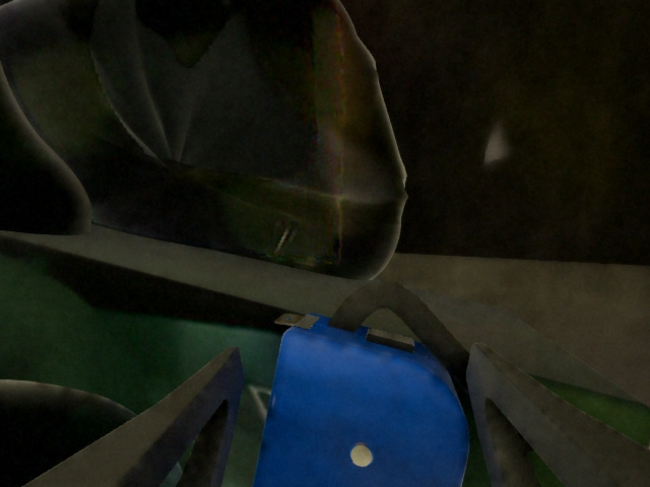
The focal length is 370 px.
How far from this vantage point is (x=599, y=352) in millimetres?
266

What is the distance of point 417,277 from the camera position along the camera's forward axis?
11.42 inches

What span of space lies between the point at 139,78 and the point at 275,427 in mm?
177

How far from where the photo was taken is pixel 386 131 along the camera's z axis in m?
0.202

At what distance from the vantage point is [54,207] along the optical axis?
187mm

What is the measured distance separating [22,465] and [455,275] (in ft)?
0.876

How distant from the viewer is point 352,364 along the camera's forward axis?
0.104 meters

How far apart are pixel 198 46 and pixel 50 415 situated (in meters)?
0.162

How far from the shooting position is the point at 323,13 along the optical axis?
0.160 m

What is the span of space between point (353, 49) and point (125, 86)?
0.117 metres

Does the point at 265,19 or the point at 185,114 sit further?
the point at 185,114

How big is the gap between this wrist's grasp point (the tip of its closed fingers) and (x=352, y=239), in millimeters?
126

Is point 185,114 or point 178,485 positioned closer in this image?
point 178,485

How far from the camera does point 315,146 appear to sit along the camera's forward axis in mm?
192

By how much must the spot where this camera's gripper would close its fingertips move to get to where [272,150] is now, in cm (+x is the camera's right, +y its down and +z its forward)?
(-3.6, -8.5, 8.2)

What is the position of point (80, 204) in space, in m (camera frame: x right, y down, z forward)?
(-0.138, -0.022, 0.207)

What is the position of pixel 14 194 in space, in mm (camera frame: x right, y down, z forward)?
(-146, -23, 173)

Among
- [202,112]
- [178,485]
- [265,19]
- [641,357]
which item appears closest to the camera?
[178,485]

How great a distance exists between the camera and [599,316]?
0.266 meters

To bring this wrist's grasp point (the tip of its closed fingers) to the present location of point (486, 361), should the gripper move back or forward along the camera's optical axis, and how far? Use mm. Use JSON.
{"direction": "back", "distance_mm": 17}

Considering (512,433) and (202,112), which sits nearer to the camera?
(512,433)

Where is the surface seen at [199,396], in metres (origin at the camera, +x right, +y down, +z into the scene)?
(-0.029, 0.035, 0.084)

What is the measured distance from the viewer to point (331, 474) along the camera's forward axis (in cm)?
10.5

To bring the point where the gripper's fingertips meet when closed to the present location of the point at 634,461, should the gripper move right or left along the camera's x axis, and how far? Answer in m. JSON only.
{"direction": "right", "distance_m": 0.039}

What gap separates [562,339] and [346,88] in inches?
9.42

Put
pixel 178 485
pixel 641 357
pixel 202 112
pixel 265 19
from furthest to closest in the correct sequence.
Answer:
pixel 641 357 → pixel 202 112 → pixel 265 19 → pixel 178 485
